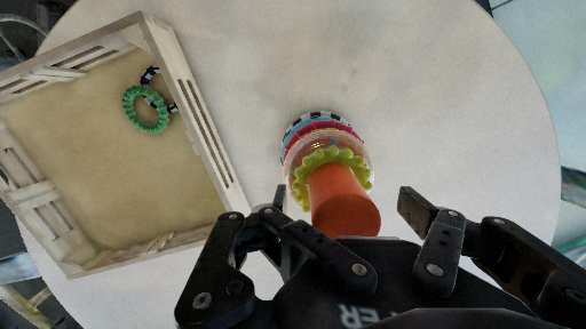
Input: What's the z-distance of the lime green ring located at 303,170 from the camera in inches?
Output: 6.6 in
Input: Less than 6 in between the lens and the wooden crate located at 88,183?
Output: No
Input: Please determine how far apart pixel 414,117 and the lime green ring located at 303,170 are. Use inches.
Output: 8.1 in
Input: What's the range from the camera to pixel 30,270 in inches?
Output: 32.9 in
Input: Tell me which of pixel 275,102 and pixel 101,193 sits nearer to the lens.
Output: Pixel 275,102
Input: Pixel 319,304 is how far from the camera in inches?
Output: 2.5 in
